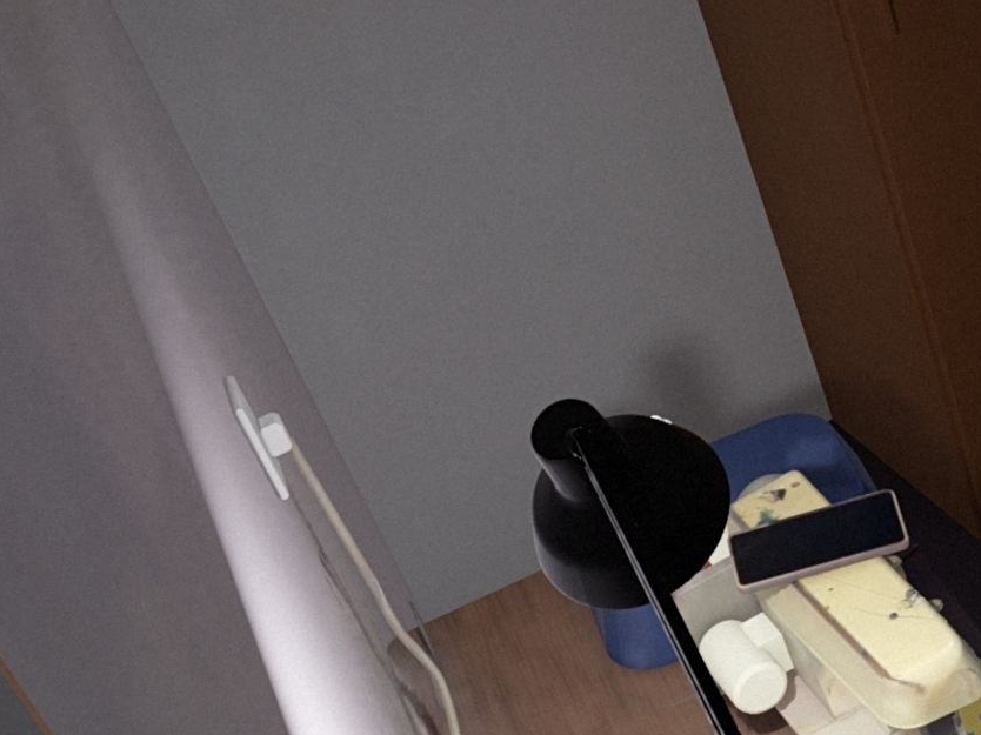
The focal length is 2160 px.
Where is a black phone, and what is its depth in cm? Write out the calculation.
Location: (854, 530)
Endpoints: (732, 565), (902, 517)
Size in the image = √((902 − 732)² + (565 − 517)²) = 177 px
Actual size ≈ 16.9 cm
Distance = focal length × actual size ÷ size in the image = 2160 × 16.9 ÷ 177 = 206.2 cm
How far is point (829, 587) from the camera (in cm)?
205.0
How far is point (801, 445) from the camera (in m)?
2.57
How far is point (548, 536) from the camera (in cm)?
142.7
